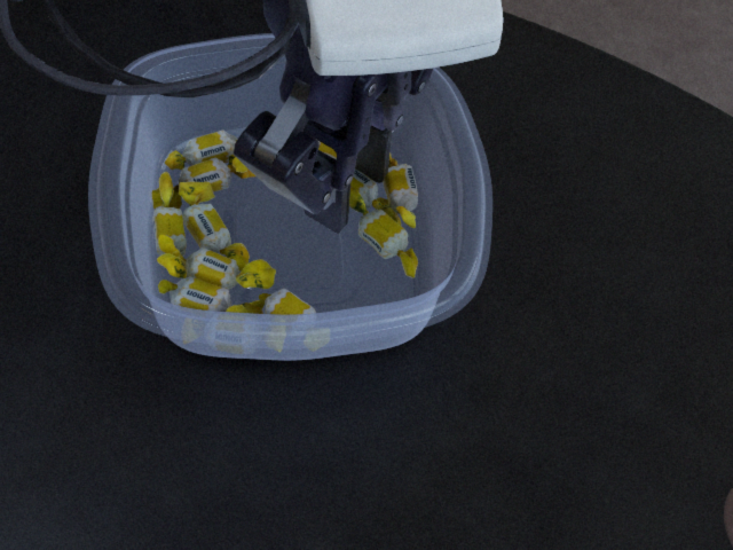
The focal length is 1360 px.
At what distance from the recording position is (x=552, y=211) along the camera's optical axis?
26.21 inches

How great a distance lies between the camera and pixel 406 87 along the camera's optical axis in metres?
0.594

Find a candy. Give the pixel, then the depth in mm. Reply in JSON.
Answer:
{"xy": [220, 148], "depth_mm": 660}

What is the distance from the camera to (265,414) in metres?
0.600

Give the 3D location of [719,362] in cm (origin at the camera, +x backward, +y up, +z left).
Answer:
(-62.3, -4.0, -16.2)

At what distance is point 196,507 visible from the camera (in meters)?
0.575

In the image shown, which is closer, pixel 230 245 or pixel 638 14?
pixel 230 245

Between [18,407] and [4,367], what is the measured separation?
0.072 ft

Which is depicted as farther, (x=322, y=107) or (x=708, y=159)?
(x=708, y=159)

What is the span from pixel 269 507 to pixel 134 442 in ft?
0.218

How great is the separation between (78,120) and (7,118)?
36mm

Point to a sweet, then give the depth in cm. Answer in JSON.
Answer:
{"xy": [400, 180], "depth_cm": 65.5}

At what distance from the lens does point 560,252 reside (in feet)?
2.141

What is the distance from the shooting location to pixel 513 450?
595 mm

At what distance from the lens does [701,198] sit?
0.673 m

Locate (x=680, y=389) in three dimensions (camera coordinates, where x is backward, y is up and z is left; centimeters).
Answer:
(-61.5, -5.2, -14.2)

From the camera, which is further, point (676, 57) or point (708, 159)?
point (676, 57)

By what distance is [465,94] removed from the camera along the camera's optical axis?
70.4 centimetres
